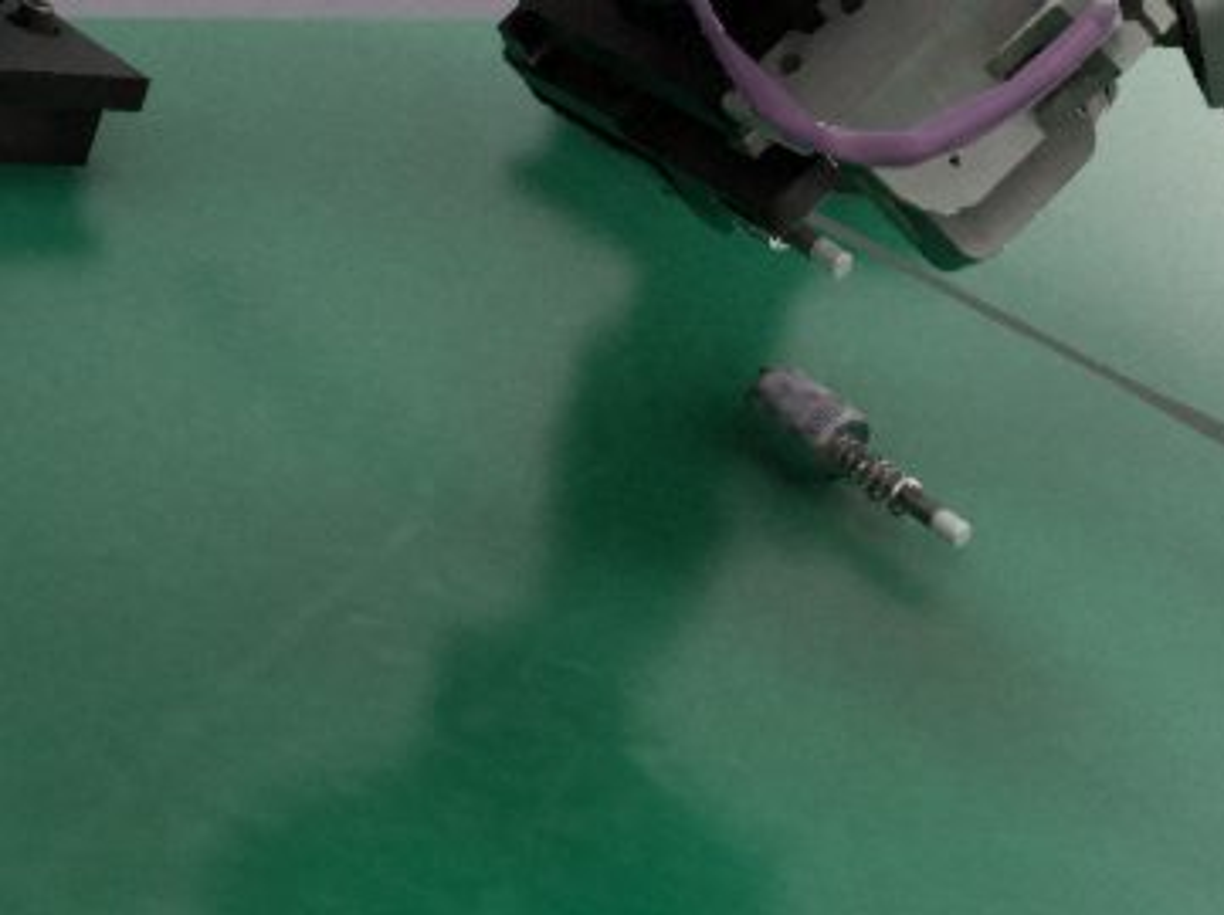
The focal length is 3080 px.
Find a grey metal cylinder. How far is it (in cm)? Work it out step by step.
Location: (788, 404)
Edges: (753, 385), (840, 449)
Apparent size = √((840 − 753)² + (449 − 385)²) = 108 px
Actual size ≈ 3.3 cm
Distance = focal length × actual size ÷ apparent size = 3080 × 3.3 ÷ 108 = 94.1 cm
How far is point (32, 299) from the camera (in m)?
0.795
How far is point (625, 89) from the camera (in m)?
0.721
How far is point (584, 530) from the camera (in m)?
0.796
